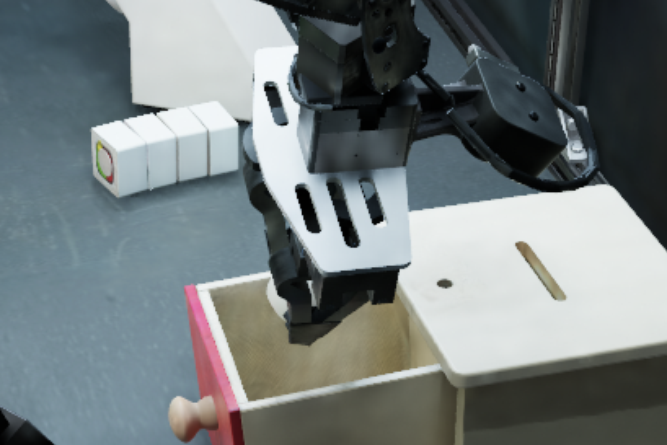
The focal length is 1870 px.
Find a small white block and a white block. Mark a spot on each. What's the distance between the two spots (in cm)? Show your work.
Small white block: pixel (111, 145), depth: about 121.6 cm
White block: pixel (196, 144), depth: about 124.2 cm
Offset across the image: about 5.2 cm
Depth offset = 124.2 - 121.6 = 2.6 cm
Straight-line distance = sqrt(offset across the image^2 + depth offset^2) = sqrt(5.2^2 + 2.6^2) = 5.8 cm
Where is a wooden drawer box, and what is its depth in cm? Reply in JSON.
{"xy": [498, 336], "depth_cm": 92.9}
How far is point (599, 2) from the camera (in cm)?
123.4
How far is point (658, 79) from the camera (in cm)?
116.3
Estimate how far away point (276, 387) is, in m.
1.033
